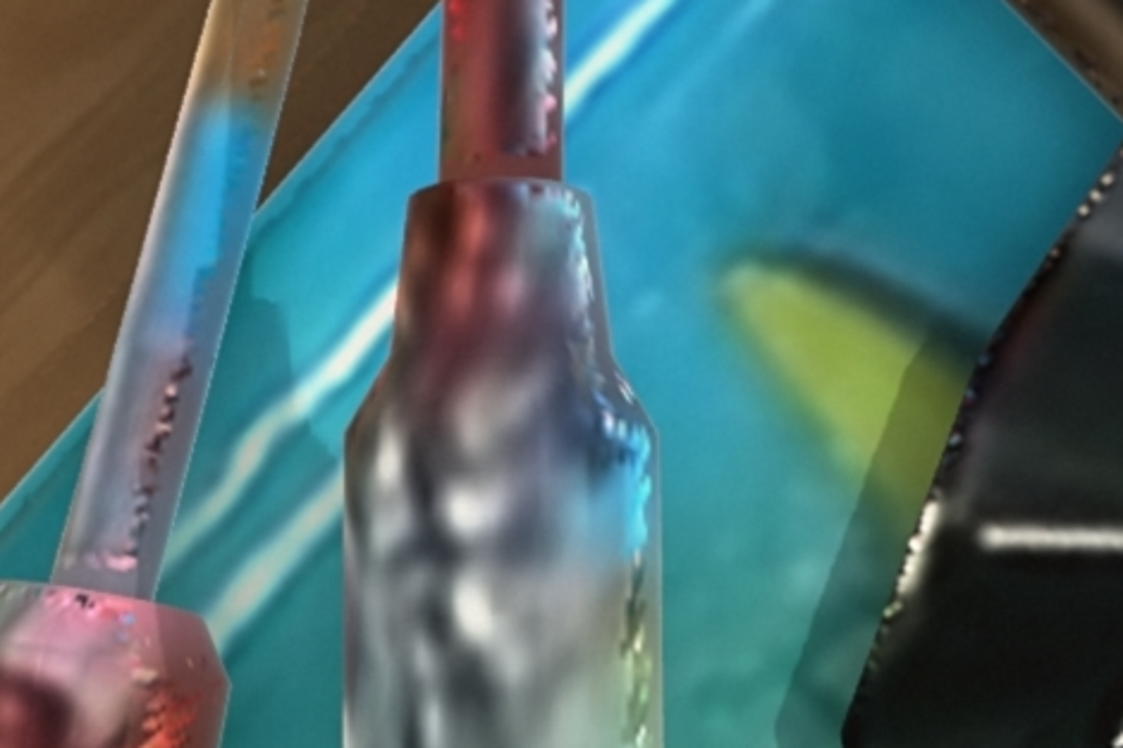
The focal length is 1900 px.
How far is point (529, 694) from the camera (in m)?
0.092
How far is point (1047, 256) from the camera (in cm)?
12.6
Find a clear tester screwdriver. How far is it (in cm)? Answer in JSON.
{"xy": [543, 584], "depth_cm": 9.2}
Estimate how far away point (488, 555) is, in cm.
9.2
